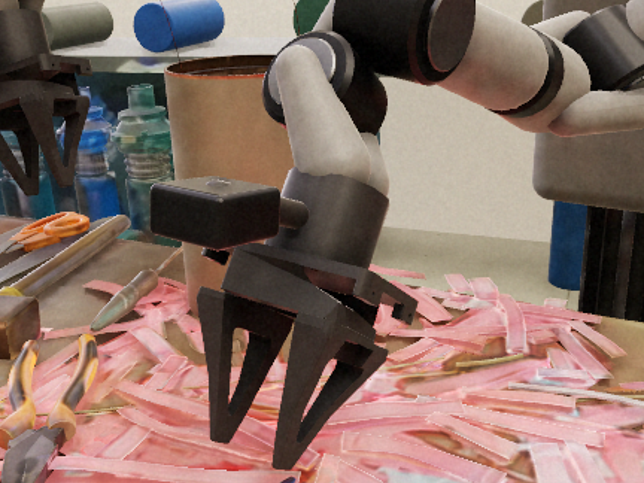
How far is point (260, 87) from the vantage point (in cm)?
54.1

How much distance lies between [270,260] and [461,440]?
18.1 centimetres

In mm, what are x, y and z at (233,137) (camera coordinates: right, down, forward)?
(-66, -77, 552)

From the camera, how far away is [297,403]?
1.152 feet

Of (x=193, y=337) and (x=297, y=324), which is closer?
(x=297, y=324)

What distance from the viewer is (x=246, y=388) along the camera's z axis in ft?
1.310

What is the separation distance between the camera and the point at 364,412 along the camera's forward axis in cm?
47.9

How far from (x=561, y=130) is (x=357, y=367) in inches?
11.31

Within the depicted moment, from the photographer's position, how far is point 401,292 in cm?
37.1

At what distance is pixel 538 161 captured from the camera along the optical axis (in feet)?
2.606

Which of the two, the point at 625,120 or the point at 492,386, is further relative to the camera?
the point at 625,120

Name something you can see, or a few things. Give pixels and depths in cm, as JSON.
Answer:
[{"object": "orange black pliers", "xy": [30, 473], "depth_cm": 41.3}, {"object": "pink strip", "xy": [485, 328], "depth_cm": 58.2}]

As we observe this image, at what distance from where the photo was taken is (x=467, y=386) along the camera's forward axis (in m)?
0.515

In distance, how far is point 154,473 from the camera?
1.380ft

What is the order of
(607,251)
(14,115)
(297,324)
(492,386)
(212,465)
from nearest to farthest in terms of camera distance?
(297,324)
(212,465)
(492,386)
(14,115)
(607,251)

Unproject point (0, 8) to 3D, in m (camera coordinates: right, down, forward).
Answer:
(-0.257, -0.186, 0.589)

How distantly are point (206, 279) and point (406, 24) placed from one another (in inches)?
11.81

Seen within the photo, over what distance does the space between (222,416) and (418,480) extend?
0.121 metres
